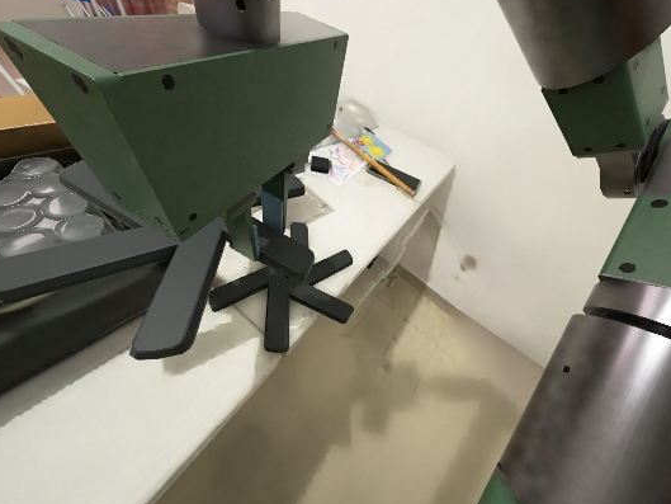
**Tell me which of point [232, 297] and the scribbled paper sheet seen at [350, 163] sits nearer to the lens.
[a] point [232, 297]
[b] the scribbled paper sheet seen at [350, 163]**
[a]

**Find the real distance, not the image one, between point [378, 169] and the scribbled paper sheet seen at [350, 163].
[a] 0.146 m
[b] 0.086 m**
[b]

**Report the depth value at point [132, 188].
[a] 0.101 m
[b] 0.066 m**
[a]

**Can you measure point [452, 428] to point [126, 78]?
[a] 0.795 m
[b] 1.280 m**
[b]

